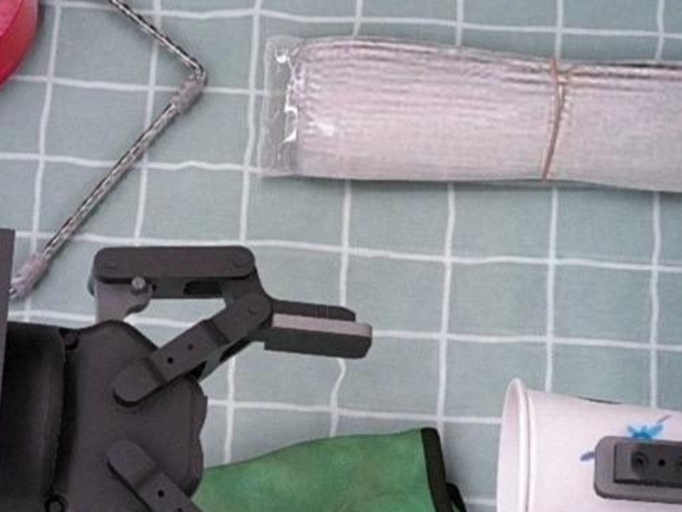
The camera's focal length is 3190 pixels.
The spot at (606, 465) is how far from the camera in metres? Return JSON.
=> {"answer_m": 1.16}
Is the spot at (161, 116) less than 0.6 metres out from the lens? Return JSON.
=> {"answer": false}
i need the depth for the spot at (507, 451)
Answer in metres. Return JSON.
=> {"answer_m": 1.23}
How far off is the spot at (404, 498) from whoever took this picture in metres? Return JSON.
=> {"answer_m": 1.39}
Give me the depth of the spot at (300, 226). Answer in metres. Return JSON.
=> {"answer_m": 1.48}
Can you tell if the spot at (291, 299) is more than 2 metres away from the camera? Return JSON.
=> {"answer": false}
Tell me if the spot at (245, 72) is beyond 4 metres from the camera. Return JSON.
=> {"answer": false}
